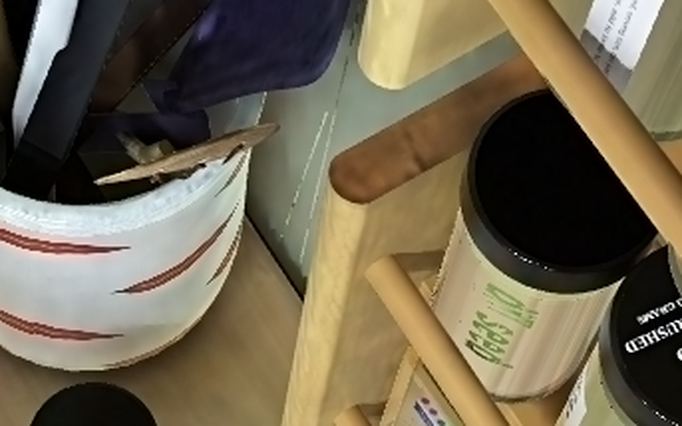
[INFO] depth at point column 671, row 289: 0.526m.
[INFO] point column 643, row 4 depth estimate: 0.429m.
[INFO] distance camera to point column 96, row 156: 0.999m.
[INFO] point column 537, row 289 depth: 0.538m.
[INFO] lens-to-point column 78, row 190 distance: 0.899m.
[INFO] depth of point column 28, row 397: 0.959m.
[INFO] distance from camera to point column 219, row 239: 0.899m.
